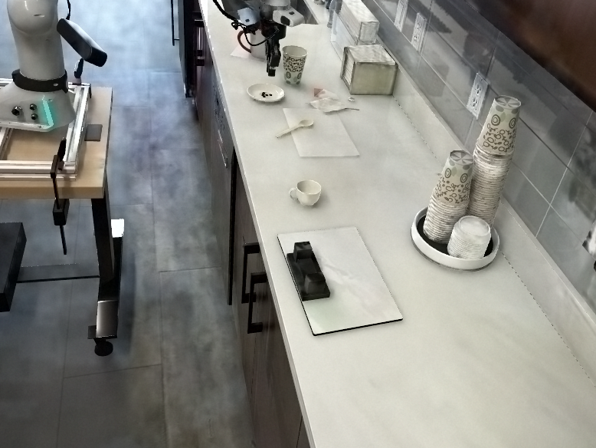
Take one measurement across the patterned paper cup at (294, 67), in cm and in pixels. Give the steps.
Actual span ≈ 13.4 cm
Edges: (294, 45), (294, 85)
Apparent span = 85 - 45 = 40 px
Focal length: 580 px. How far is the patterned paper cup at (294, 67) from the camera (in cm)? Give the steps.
Depth = focal length × actual span / apparent span = 580 × 13.4 / 40 = 194.3 cm
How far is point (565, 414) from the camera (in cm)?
110.2
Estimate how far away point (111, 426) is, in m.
1.807
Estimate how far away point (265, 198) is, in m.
1.457
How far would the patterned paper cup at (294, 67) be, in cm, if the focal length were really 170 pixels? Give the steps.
Depth = focal length × actual span / apparent span = 170 × 13.4 / 40 = 57.0 cm
